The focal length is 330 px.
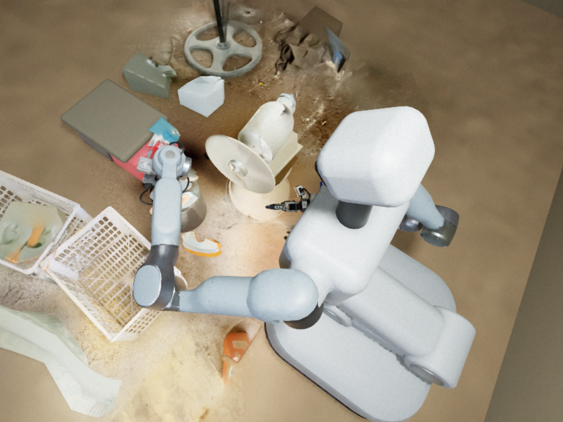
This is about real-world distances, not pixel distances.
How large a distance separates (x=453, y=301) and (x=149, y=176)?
117.2 centimetres

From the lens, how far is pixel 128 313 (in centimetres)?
131.7

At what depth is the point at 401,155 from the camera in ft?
1.522

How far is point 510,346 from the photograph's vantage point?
1.442 m

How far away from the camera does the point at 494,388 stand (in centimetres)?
139.1

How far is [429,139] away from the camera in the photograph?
0.510m

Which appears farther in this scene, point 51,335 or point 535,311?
point 535,311

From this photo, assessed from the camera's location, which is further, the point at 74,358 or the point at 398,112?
the point at 74,358

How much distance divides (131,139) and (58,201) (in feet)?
1.242

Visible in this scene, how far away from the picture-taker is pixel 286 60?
1875 millimetres

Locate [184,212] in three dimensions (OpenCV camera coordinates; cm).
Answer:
(-38.6, 0.4, 131.3)

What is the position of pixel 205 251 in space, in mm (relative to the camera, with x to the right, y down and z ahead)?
(-323, 170, 1398)

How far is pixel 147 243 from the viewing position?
3.951 feet

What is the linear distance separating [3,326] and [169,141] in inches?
34.10

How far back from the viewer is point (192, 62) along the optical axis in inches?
73.11

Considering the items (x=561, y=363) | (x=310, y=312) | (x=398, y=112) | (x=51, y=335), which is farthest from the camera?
(x=561, y=363)

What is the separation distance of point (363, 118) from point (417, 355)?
780 millimetres
